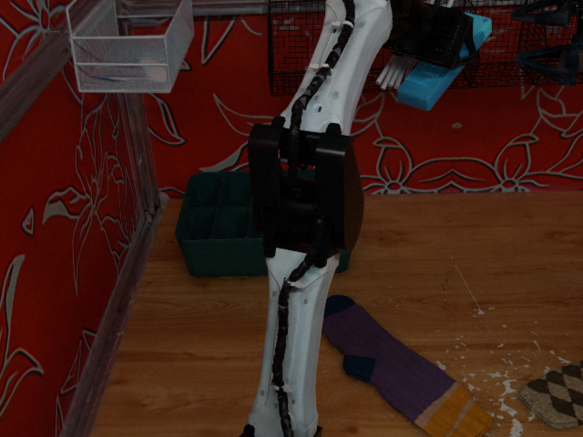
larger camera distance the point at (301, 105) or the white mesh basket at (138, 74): The white mesh basket at (138, 74)
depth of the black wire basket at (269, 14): 1159 millimetres
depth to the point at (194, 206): 1307 millimetres
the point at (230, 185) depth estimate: 1331 millimetres
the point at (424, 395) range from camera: 936 millimetres
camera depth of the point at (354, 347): 1016 millimetres
